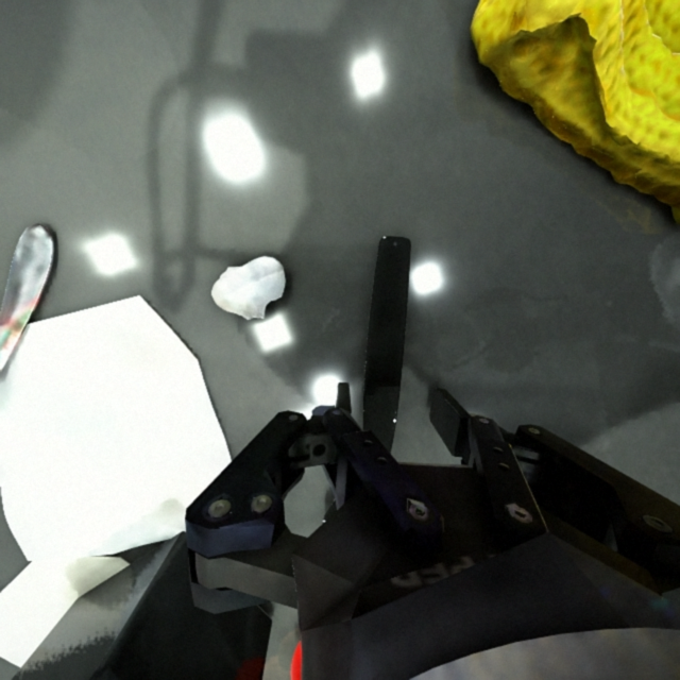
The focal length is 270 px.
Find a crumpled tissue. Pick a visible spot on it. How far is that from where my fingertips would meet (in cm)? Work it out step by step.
Where the fingertips would meet: at (389, 398), depth ≈ 16.9 cm
Crumpled tissue: at (239, 283), depth ≈ 14.4 cm
Forward = object depth - fingertip depth = 14.4 - 16.9 = -2.5 cm
Right of the fingertips ≈ -8.4 cm
Down from the fingertips ≈ -6.6 cm
Total distance = √(forward² + right² + down²) = √((-2.5)² + (-8.4)² + (-6.6)²) = 11.0 cm
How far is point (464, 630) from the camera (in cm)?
3.4
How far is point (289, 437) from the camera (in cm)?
10.1
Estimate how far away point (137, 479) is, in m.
0.177
